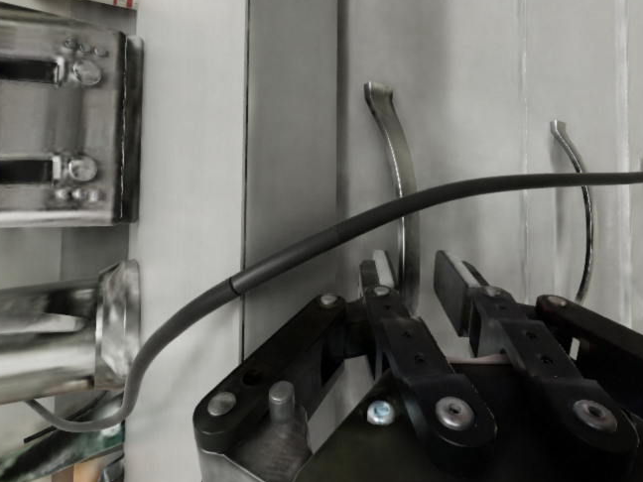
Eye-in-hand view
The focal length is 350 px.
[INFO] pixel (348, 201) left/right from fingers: left: 2.8 cm
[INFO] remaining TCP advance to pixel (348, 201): 2.2 cm
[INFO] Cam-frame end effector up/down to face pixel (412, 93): up
